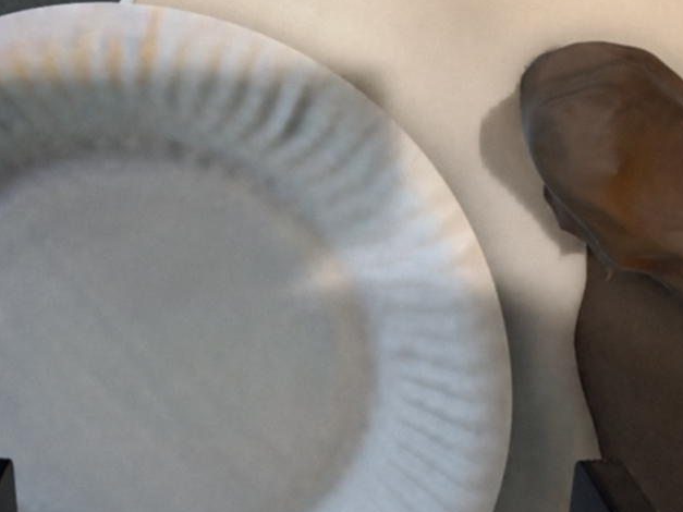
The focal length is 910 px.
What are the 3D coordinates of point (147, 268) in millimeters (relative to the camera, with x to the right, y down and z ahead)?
(-60, 4, 279)

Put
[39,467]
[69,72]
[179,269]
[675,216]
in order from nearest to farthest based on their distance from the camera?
[675,216], [69,72], [179,269], [39,467]

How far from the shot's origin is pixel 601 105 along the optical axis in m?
0.206

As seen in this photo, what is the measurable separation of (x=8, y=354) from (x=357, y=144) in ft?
0.455

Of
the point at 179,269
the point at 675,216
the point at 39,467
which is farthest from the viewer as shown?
the point at 39,467

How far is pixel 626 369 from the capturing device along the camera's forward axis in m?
0.260

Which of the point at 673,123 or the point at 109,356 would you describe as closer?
the point at 673,123

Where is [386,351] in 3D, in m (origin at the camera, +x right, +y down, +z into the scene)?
(0.013, 0.029, 0.280)

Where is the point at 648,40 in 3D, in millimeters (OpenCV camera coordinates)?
(81, -57, 247)

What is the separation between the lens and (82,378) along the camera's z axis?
294 millimetres

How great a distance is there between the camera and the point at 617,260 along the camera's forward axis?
227mm

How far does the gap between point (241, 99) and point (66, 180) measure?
0.064 metres

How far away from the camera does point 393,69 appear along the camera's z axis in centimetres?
25.4

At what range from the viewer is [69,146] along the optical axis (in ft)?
0.880

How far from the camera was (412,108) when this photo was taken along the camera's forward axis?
258mm

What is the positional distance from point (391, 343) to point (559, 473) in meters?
0.069

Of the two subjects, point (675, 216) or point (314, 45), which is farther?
point (314, 45)

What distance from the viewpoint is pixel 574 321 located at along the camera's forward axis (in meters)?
0.276

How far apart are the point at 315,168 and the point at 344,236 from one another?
2.4 centimetres

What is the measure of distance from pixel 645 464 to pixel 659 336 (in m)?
0.040

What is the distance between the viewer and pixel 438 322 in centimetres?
26.3

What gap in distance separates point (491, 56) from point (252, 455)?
0.147m
